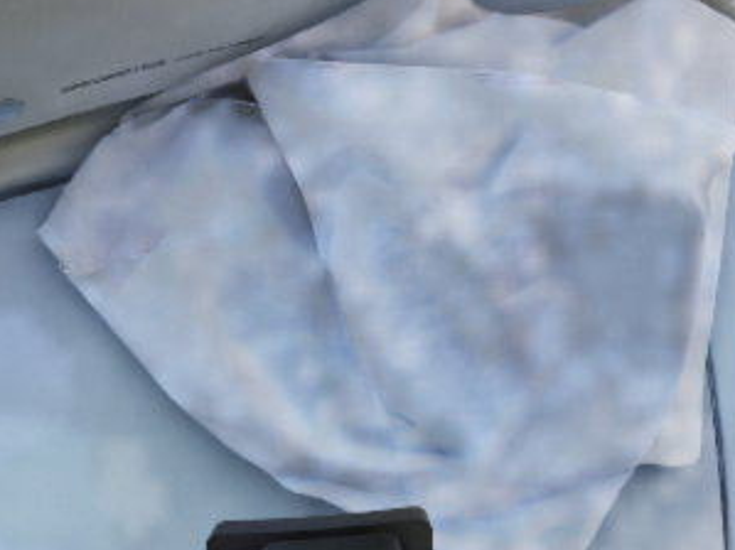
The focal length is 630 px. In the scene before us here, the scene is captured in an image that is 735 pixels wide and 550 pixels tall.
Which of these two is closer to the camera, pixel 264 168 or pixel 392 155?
pixel 392 155

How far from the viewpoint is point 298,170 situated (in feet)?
0.797

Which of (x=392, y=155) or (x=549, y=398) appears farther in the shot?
(x=549, y=398)

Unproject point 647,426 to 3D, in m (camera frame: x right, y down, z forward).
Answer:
(0.114, 0.064, 0.236)

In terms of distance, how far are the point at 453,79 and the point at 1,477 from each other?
12.06 inches

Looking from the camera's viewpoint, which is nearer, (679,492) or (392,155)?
(392,155)

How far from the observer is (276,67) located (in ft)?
0.833

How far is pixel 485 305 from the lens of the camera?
233 mm

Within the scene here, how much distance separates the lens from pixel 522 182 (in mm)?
214

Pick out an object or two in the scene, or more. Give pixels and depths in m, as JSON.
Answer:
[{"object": "white cloth", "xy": [352, 325], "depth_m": 0.251}]

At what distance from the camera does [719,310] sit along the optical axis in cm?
30.6

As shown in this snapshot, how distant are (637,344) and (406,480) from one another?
114mm

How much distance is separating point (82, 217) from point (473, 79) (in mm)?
192

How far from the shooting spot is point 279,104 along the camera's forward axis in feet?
0.820

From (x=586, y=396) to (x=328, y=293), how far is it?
0.384 feet

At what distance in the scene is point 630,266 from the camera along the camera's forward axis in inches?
8.45

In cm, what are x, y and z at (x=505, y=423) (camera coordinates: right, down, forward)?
(5.9, 6.4, 26.1)

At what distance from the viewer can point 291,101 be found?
0.796 feet
